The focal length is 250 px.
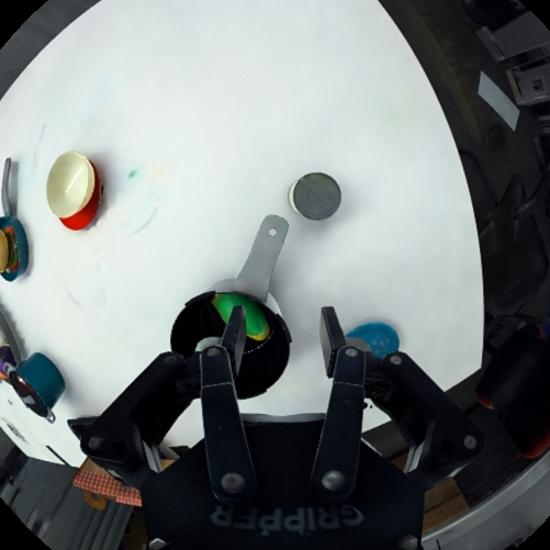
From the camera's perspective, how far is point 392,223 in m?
0.274

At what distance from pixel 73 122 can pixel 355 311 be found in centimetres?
47.6

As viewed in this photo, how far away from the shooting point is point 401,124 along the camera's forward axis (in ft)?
0.776

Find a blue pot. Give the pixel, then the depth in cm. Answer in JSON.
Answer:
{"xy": [37, 378], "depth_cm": 27.8}

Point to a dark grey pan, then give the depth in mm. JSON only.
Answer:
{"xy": [11, 338], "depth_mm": 295}

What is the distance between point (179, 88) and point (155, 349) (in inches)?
13.65

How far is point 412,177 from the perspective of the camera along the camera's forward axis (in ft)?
0.841

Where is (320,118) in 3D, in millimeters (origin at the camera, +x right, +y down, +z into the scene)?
(49, -176, 237)

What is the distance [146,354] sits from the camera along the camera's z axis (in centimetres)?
32.2

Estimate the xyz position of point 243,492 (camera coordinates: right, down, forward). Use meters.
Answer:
(-0.008, 0.053, 0.044)

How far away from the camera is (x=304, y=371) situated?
333 millimetres

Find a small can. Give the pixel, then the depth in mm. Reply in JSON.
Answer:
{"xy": [323, 192], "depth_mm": 205}

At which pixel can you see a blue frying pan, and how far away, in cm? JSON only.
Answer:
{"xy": [24, 256], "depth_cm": 25.9}

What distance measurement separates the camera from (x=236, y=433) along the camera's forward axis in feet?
0.200

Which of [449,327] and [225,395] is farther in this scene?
[449,327]

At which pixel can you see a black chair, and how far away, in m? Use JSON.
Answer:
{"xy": [524, 380], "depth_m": 0.607}

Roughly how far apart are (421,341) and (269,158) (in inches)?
13.16

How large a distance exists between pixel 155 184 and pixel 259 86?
0.166 meters

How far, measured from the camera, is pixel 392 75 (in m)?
0.216

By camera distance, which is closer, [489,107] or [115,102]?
[115,102]

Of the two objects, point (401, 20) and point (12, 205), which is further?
point (401, 20)

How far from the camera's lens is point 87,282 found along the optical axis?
11.36 inches

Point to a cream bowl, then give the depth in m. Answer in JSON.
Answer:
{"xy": [67, 199], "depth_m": 0.236}
